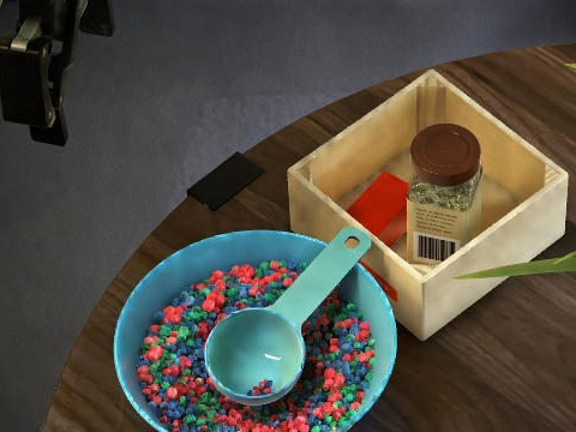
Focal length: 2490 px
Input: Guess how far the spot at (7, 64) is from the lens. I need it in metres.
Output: 1.41m
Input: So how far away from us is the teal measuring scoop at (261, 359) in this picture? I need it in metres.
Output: 1.56m
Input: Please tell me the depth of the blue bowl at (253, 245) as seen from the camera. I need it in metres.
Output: 1.59m
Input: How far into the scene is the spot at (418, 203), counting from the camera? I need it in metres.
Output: 1.59m
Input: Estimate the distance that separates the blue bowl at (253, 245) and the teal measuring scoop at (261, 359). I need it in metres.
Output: 0.08m
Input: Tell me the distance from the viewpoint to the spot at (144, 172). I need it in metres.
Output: 2.52m
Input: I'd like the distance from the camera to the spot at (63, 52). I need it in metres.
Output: 1.45m
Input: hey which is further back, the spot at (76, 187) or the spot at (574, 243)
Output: the spot at (76, 187)
